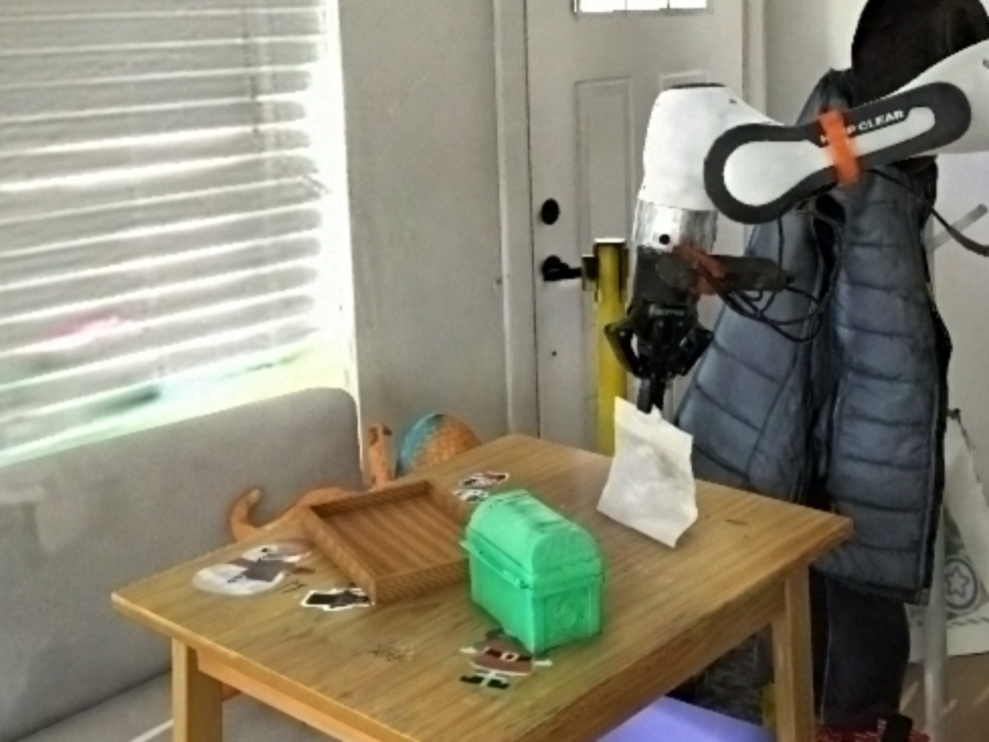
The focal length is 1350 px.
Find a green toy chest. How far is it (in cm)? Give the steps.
Position in the image: (565, 601)
Endpoints: (473, 513), (602, 632)
Apparent size = sqrt((602 - 473)^2 + (632 - 513)^2) = 176 px
True size ≈ 16.5 cm
Distance = focal length * true size / apparent size = 1350 * 16.5 / 176 = 126.6 cm
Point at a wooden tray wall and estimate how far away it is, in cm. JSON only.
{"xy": [429, 573], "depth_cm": 133.9}
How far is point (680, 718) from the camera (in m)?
2.09
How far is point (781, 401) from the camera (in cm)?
182.1
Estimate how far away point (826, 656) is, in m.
1.93
